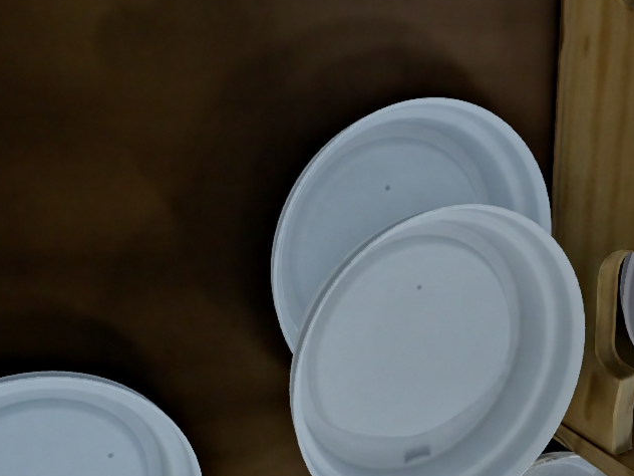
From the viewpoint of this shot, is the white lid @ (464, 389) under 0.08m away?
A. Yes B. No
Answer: B
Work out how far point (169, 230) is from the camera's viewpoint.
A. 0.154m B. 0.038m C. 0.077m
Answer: A
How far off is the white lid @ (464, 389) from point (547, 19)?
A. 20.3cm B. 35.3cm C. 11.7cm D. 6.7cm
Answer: C
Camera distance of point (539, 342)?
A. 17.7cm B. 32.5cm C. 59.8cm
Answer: A
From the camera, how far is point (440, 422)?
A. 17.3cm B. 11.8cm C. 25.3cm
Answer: A
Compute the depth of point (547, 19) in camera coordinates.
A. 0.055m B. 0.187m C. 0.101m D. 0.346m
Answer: B
